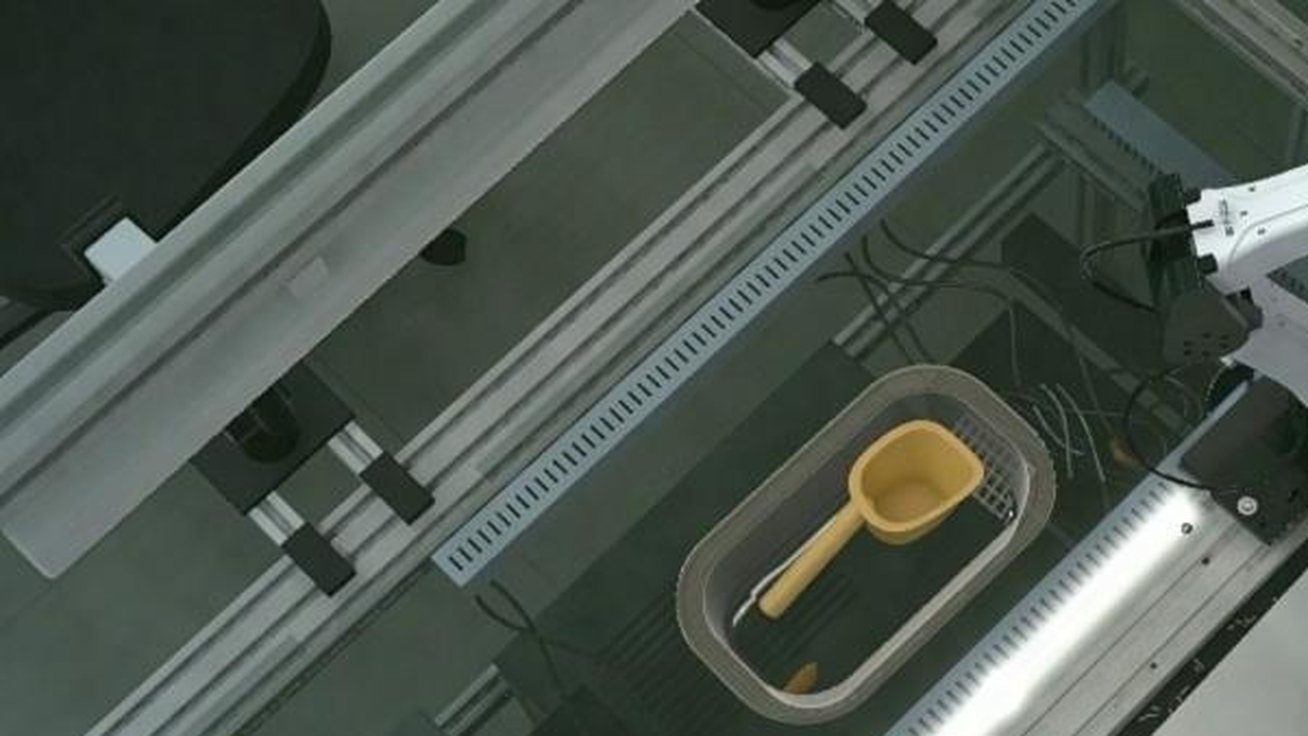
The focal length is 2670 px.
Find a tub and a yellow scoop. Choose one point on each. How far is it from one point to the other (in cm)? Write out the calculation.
Tub: pixel (727, 589), depth ≈ 221.1 cm
Yellow scoop: pixel (904, 491), depth ≈ 224.4 cm
Offset across the image ≈ 16.8 cm
Depth offset = 224.4 - 221.1 = 3.3 cm
Straight-line distance = √(offset across the image² + depth offset²) = √(16.8² + 3.3²) = 17.1 cm
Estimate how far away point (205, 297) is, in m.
1.252
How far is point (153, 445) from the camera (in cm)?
129.2
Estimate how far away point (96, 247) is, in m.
2.097
